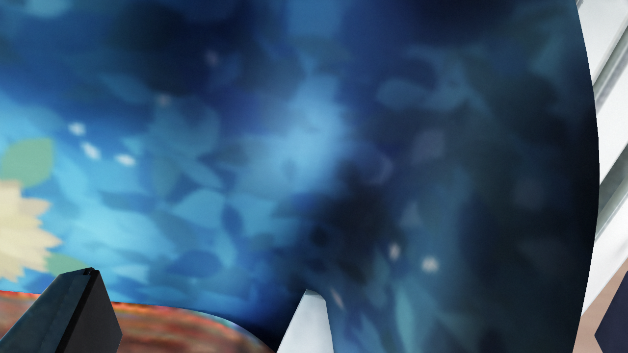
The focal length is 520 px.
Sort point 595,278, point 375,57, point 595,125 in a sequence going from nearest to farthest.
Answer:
point 595,125
point 375,57
point 595,278

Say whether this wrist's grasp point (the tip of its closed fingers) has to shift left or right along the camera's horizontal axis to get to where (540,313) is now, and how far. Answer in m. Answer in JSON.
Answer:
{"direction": "right", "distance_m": 0.038}

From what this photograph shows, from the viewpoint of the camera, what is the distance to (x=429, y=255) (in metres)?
0.131

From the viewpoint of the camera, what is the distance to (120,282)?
17.1cm

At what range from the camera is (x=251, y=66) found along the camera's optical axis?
0.125m

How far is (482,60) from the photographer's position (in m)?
0.109

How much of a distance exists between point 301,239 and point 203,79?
5.7cm

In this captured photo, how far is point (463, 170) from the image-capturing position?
0.121 metres

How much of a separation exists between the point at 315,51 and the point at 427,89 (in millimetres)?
27

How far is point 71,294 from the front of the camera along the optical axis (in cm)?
9.2

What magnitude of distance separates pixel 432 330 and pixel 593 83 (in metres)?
0.073

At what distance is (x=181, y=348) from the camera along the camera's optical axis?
0.626ft

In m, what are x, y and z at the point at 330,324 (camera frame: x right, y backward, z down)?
(0.005, -0.168, 0.048)

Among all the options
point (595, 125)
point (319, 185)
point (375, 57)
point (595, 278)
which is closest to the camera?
point (595, 125)

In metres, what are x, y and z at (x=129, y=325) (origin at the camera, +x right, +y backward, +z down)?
(-0.065, -0.184, 0.052)

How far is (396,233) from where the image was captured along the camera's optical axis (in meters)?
0.140

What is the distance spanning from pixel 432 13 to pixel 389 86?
0.020m

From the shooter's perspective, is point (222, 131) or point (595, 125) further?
point (222, 131)

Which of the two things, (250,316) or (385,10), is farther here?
(250,316)

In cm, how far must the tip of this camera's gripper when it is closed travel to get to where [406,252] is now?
2.5

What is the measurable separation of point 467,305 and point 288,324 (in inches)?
2.97

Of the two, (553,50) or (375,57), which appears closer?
(553,50)

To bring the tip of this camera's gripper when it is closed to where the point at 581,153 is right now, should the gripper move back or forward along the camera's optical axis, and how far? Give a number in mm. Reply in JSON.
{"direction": "back", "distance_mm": 19}

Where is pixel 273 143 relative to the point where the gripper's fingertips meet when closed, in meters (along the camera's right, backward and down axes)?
(-0.020, -0.020, -0.023)

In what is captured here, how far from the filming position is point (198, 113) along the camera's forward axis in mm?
133

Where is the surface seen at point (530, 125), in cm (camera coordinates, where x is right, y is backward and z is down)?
(4.4, -10.7, -1.0)

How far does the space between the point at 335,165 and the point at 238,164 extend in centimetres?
2.7
